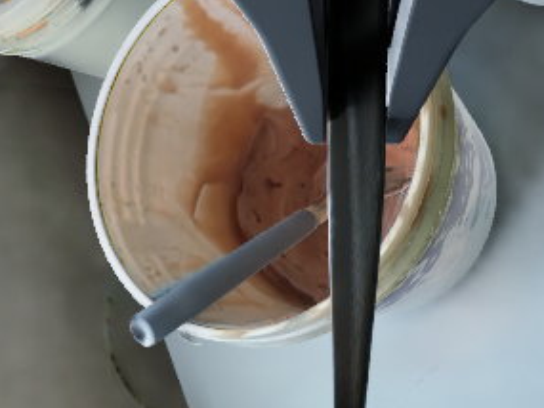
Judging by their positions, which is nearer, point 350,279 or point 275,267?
point 350,279

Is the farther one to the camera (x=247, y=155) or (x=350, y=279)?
(x=247, y=155)

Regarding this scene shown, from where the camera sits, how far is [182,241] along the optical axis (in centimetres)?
46.4

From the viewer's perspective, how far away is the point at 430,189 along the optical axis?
335 mm

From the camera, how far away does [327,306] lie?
0.338 meters

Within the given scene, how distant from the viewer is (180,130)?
47.7 cm

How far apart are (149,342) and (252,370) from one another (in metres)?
0.229

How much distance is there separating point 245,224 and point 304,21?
42.2cm

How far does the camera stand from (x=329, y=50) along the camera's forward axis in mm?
129

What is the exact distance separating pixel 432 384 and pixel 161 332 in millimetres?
224

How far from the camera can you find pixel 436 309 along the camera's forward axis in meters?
0.508

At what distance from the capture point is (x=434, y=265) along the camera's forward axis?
41.0 cm

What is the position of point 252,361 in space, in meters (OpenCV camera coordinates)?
(-0.014, 0.118, 0.570)

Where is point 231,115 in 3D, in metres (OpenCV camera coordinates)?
(-0.026, -0.058, 0.508)

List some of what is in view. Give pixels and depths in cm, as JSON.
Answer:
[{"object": "spatula spoon", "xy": [176, 311], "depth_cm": 36.0}]

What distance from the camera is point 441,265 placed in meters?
0.425

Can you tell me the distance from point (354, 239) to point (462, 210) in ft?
0.990

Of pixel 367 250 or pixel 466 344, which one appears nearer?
pixel 367 250
